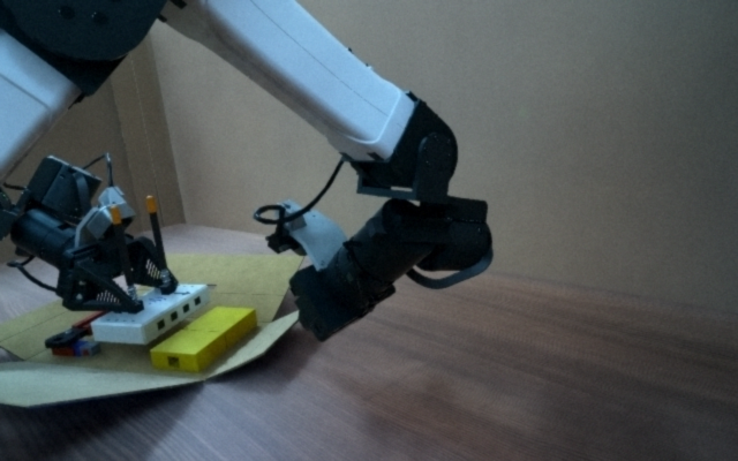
depth check: the yellow block @ 194,347 vs point 215,193, which is farther
[A] point 215,193 [B] the yellow block @ 194,347
Answer: A
depth check: the cable connector @ 92,350 vs point 473,392, which is farther
[A] point 473,392 [B] the cable connector @ 92,350
Answer: B
depth check: the router @ 182,302 vs point 513,278, which is farther
[A] the router @ 182,302 [B] point 513,278
Answer: B
depth check: point 99,106 vs point 494,182, which is farther
[A] point 99,106 [B] point 494,182
Answer: A
depth check: point 159,91 vs point 311,114, which is farther
[A] point 159,91 [B] point 311,114
Answer: A
Q: distance between the cable connector @ 92,350 and the yellow block @ 194,347?
[A] 3 inches [B] 6 inches
Answer: B
